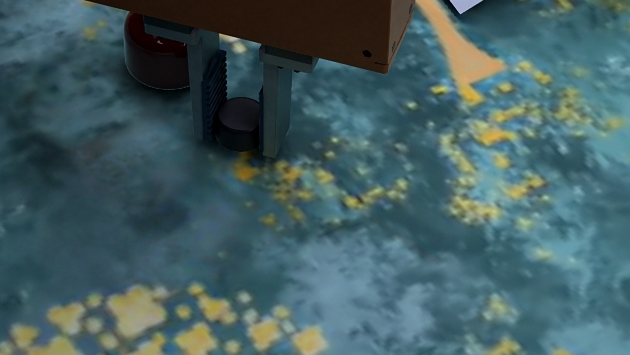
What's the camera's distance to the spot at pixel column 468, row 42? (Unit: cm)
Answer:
Approx. 111.0 centimetres.
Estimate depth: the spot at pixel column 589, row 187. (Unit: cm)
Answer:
Approx. 103.9 centimetres.
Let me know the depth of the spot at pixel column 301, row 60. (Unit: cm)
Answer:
Approx. 97.2 centimetres.
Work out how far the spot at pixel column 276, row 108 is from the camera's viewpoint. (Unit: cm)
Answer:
Approx. 101.2 centimetres.
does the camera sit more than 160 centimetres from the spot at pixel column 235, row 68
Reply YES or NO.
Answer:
NO.
